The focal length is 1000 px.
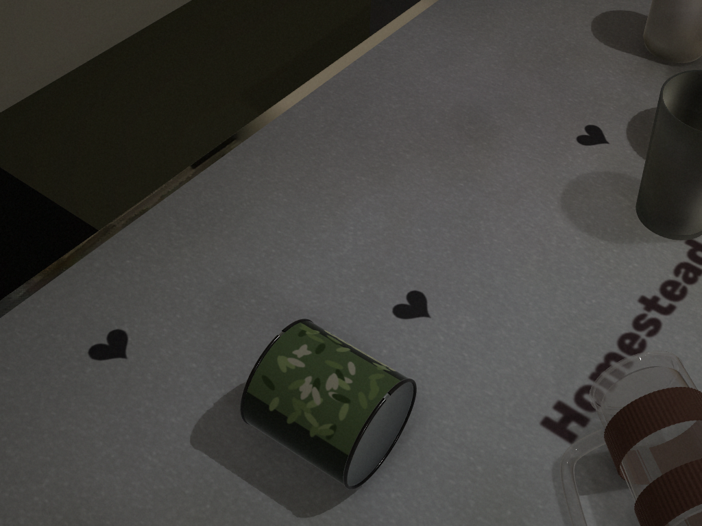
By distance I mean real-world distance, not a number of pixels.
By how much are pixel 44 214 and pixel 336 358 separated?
96.2 cm

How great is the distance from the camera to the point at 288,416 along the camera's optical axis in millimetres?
570

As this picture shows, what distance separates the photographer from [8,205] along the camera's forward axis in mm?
1440

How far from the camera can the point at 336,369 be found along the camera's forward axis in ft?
1.876

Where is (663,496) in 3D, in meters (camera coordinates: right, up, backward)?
(0.171, -0.128, -0.544)

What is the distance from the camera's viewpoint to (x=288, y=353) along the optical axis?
580 mm

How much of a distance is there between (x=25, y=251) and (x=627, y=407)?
39.76 inches

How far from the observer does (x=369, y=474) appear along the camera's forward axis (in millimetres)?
605

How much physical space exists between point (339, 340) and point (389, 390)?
51 millimetres

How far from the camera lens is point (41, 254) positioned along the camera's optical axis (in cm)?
137.7

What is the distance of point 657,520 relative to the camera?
543mm

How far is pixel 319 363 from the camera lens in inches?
22.62

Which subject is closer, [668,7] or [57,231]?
[668,7]

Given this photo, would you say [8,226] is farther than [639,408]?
Yes

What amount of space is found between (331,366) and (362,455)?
0.180 feet

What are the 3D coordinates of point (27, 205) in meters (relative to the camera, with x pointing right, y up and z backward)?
(-0.467, 0.084, -1.441)

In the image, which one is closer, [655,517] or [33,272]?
[655,517]
